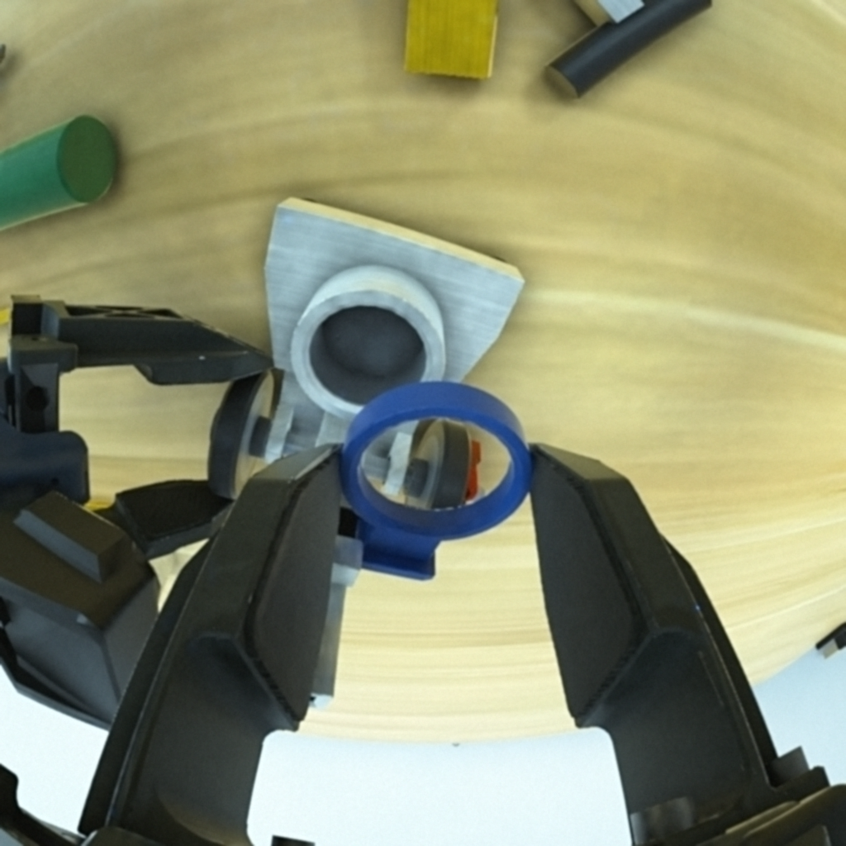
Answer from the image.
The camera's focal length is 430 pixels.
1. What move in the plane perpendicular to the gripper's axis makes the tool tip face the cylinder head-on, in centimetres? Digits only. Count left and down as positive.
10.6, -7.7
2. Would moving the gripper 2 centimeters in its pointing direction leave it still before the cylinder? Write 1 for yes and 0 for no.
1
